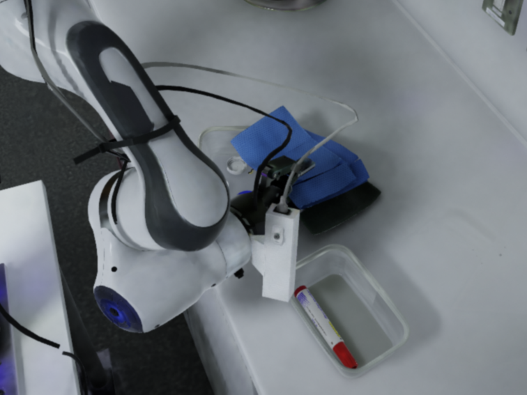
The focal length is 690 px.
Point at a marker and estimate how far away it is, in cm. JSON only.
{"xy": [304, 295], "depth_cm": 94.3}
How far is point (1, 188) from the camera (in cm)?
217.5
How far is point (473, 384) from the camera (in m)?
0.890
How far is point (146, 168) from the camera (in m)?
0.686
